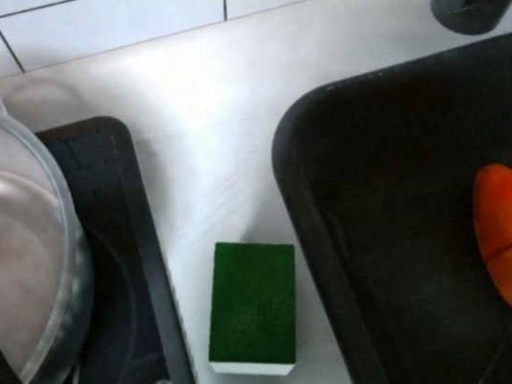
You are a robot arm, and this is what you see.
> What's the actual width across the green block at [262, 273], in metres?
It's about 0.026 m across.
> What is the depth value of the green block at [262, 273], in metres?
Roughly 0.169 m.
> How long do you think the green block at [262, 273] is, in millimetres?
That's around 43 mm.
